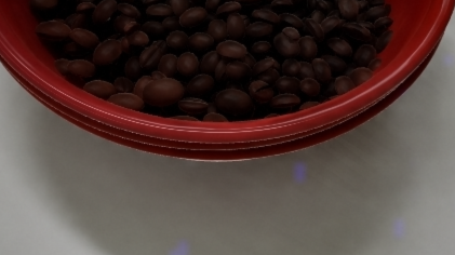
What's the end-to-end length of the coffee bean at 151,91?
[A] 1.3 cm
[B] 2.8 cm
A
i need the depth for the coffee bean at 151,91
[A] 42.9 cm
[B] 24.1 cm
B
